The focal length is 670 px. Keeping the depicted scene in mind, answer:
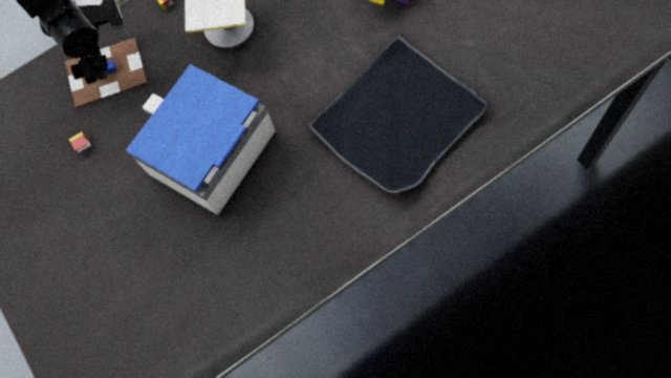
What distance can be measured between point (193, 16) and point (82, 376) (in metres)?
0.62

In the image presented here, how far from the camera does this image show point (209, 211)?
1.14 m

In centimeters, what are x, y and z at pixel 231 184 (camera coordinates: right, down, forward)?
(-17.5, -0.8, 112.3)

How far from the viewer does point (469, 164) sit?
112.8 centimetres

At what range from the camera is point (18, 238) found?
115.9cm

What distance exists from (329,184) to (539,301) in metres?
0.89

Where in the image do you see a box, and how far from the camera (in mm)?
(193, 125), 1079 mm

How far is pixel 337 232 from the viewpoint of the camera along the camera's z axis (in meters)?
1.11

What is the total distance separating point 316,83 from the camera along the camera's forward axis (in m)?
1.21

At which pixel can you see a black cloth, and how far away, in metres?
[415,123], 1.159 metres

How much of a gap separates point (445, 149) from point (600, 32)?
36.1 centimetres

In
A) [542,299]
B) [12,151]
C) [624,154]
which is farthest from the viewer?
[624,154]

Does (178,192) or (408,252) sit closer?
(178,192)

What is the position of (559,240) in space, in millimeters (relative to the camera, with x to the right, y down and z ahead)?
(610, 142, 1824)

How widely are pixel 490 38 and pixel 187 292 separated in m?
0.69

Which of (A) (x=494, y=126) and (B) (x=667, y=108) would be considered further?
(B) (x=667, y=108)

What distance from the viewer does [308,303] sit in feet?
3.51

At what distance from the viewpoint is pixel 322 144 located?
1167 mm

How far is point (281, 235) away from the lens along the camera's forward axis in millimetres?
1115
